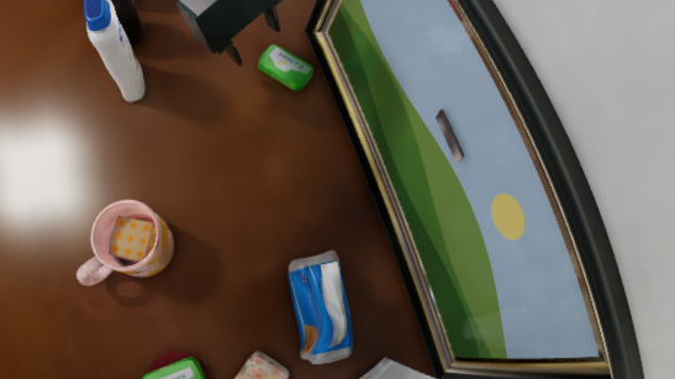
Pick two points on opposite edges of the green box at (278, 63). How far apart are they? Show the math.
Real size ≈ 9.0 cm
Opposite edges: (262, 53), (308, 81)
Apparent size = √((308 − 262)² + (81 − 53)²) = 54 px
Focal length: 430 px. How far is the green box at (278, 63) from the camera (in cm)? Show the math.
Depth = focal length × real size / apparent size = 430 × 9.0 / 54 = 71.7 cm
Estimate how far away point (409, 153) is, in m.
0.552
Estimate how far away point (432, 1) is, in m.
0.430
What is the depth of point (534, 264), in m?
0.368
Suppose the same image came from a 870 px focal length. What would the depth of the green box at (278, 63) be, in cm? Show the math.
Depth = focal length × real size / apparent size = 870 × 9.0 / 54 = 145.0 cm
